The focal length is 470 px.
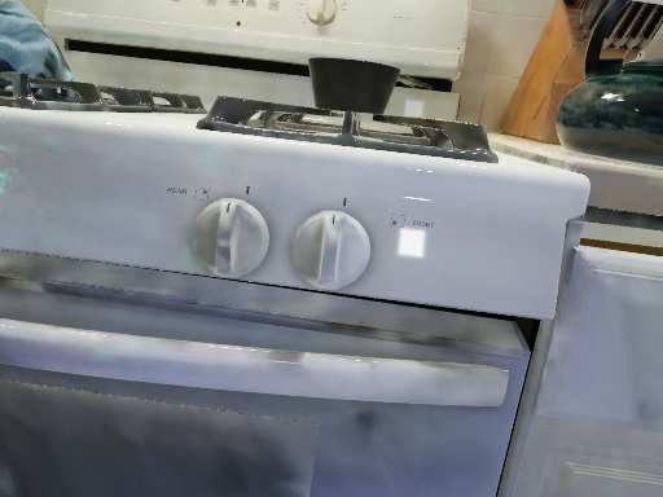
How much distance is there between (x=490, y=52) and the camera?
91.5 centimetres

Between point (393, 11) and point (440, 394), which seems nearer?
point (440, 394)

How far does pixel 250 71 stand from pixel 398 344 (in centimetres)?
67.4

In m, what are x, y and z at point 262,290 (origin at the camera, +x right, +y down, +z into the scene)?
(-0.060, 0.037, 0.404)

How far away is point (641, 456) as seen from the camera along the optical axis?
462 millimetres

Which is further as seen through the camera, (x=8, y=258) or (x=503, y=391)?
(x=8, y=258)

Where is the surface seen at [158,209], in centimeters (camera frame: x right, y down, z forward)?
(-13.2, -3.0, 35.5)

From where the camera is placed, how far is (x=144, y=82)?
882mm

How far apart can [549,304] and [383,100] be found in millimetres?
254

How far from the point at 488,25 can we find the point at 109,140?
2.639 ft

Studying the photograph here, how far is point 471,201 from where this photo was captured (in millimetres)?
344

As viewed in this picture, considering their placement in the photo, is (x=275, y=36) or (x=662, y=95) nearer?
(x=662, y=95)

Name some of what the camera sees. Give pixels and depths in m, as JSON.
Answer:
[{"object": "dark kettle", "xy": [615, 124], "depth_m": 0.441}, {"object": "burner grate", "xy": [20, 87], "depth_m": 0.407}, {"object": "small black pan", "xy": [346, 86], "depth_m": 0.443}, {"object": "stove knob", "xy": [228, 224], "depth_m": 0.321}]

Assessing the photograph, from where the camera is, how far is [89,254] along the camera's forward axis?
14.09 inches

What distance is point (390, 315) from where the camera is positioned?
0.39 metres

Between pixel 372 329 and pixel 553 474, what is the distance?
0.28m

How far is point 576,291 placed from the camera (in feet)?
1.14

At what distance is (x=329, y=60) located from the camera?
1.428ft
